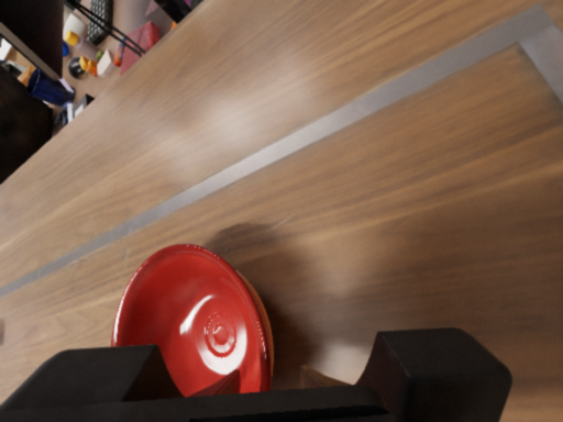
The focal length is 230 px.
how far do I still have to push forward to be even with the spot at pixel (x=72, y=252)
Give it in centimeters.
24.4
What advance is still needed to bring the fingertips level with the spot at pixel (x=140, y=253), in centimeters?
16.5
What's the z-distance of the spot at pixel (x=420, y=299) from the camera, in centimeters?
14.9
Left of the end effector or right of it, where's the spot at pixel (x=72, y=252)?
left
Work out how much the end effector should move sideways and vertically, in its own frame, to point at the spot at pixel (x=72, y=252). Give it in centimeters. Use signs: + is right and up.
[-30.0, -3.1]
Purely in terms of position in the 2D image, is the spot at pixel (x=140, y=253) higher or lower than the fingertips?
Higher.
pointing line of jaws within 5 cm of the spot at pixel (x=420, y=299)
No.
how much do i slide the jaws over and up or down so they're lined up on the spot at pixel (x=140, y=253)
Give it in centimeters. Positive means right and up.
[-15.4, 0.2]
